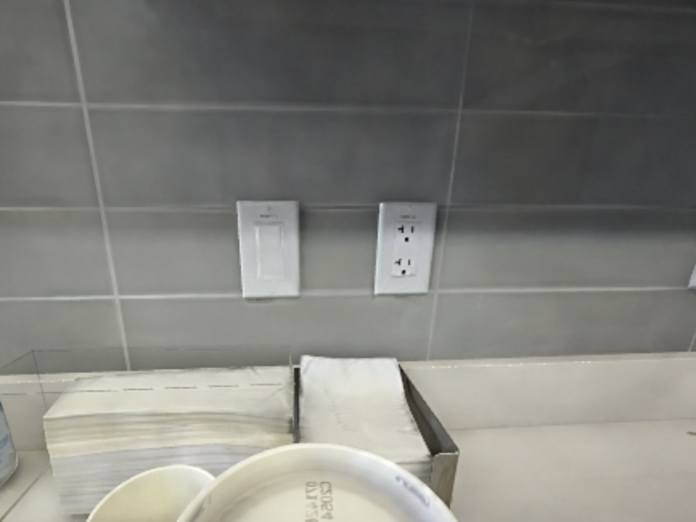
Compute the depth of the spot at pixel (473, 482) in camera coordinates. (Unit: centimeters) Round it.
approx. 38cm
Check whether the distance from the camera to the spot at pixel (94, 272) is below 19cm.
nope
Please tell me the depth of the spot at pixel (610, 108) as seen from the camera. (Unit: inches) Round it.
approx. 18in
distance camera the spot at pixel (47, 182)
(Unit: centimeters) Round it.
approx. 34cm
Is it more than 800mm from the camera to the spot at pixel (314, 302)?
nope
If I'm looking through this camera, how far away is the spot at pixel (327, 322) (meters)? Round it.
approx. 0.43m
